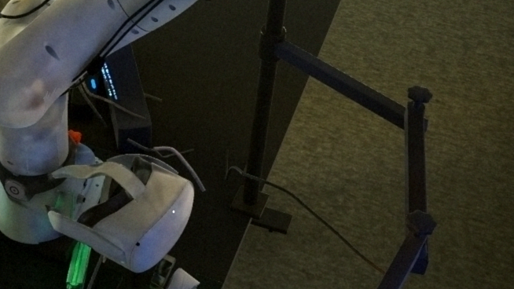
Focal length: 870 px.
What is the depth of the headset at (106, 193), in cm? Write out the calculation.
Physical size ~ 20.1 cm
Endpoints: (65, 166), (176, 240)
Apparent size = sqrt((176 - 65)**2 + (240 - 166)**2) = 133 px
Depth = focal length * physical size / apparent size = 870 * 20.1 / 133 = 131.5 cm
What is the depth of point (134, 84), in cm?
172.1
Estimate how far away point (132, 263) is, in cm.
121.0
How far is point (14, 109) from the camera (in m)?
1.149
